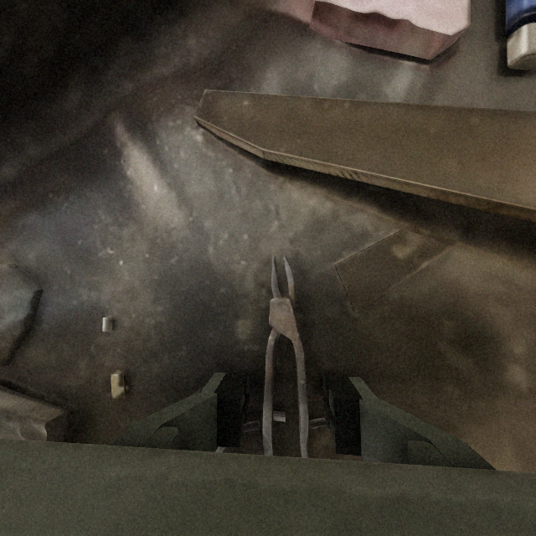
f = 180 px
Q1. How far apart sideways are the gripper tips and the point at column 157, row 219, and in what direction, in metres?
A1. 0.066 m left.

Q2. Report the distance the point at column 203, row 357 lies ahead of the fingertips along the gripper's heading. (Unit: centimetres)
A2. 0.6 cm.

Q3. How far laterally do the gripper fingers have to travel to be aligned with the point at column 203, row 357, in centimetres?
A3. 4.0 cm left.

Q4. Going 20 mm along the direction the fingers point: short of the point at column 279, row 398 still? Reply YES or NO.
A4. NO.

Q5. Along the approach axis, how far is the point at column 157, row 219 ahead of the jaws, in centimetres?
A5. 0.5 cm.

